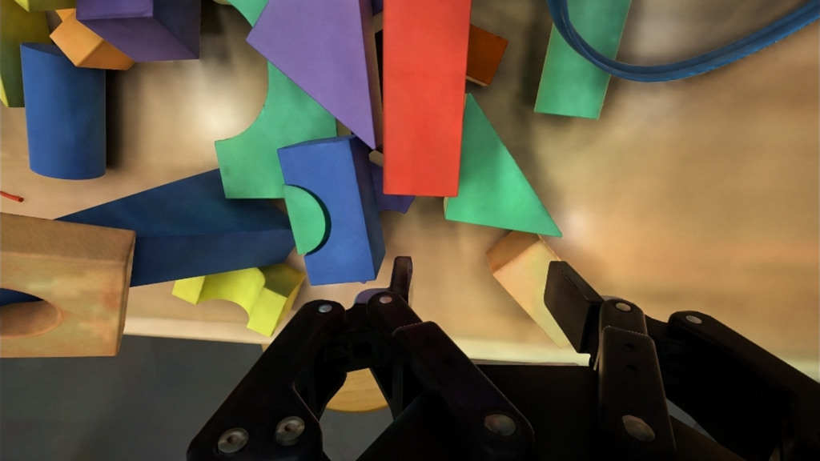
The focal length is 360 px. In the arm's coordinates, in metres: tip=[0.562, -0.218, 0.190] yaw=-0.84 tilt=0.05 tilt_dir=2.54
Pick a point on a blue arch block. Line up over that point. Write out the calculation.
Blue arch block: pixel (346, 253)
Where the gripper would land: (461, 212)
Gap right in the picture ≈ -0.066 m
Gap up in the picture ≈ -0.001 m
Picture right, in the arm's axes = (cos(yaw), sin(yaw)) = (cos(-0.84), sin(-0.84)) = (0.667, -0.745)
Picture up, in the arm's axes = (-sin(yaw), cos(yaw)) = (0.745, 0.667)
Move = gap right × picture right + gap up × picture up = -0.066 × (0.667, -0.745) + (-0.001) × (0.745, 0.667) = (-0.045, 0.049) m
Goal = tip + move = (0.562, -0.218) + (-0.045, 0.049) = (0.517, -0.169) m
Distance to move = √((-0.045)² + 0.049²) = 0.067 m
Lined up before moving (within 0.02 m)? 0.067 ≥ 0.02, so no
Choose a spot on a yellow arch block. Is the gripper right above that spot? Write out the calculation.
Yellow arch block: pixel (271, 290)
Where the gripper would land: (461, 212)
Gap right in the picture ≈ -0.128 m
Gap up in the picture ≈ -0.049 m
Picture right, in the arm's axes = (cos(yaw), sin(yaw)) = (cos(-0.84), sin(-0.84)) = (0.667, -0.745)
Picture up, in the arm's axes = (-sin(yaw), cos(yaw)) = (0.745, 0.667)
Move = gap right × picture right + gap up × picture up = -0.128 × (0.667, -0.745) + (-0.049) × (0.745, 0.667) = (-0.122, 0.063) m
Goal = tip + move = (0.562, -0.218) + (-0.122, 0.063) = (0.440, -0.155) m
Distance to move = √((-0.122)² + 0.063²) = 0.137 m
Lined up (within 0.02 m)? 0.137 ≥ 0.02, so no
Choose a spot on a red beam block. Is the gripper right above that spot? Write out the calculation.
Red beam block: pixel (412, 70)
Where the gripper would land: (461, 212)
Gap right in the picture ≈ -0.033 m
Gap up in the picture ≈ 0.087 m
Picture right, in the arm's axes = (cos(yaw), sin(yaw)) = (cos(-0.84), sin(-0.84)) = (0.667, -0.745)
Picture up, in the arm's axes = (-sin(yaw), cos(yaw)) = (0.745, 0.667)
Move = gap right × picture right + gap up × picture up = -0.033 × (0.667, -0.745) + 0.087 × (0.745, 0.667) = (0.043, 0.083) m
Goal = tip + move = (0.562, -0.218) + (0.043, 0.083) = (0.605, -0.135) m
Distance to move = √(0.043² + 0.083²) = 0.093 m
Lined up (within 0.02 m)? 0.093 ≥ 0.02, so no
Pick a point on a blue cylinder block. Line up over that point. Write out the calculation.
Blue cylinder block: pixel (81, 135)
Where the gripper would land: (461, 212)
Gap right in the picture ≈ -0.245 m
Gap up in the picture ≈ 0.049 m
Picture right, in the arm's axes = (cos(yaw), sin(yaw)) = (cos(-0.84), sin(-0.84)) = (0.667, -0.745)
Picture up, in the arm's axes = (-sin(yaw), cos(yaw)) = (0.745, 0.667)
Move = gap right × picture right + gap up × picture up = -0.245 × (0.667, -0.745) + 0.049 × (0.745, 0.667) = (-0.127, 0.215) m
Goal = tip + move = (0.562, -0.218) + (-0.127, 0.215) = (0.435, -0.003) m
Distance to move = √((-0.127)² + 0.215²) = 0.250 m
Lined up before moving (within 0.02 m)? 0.250 ≥ 0.02, so no
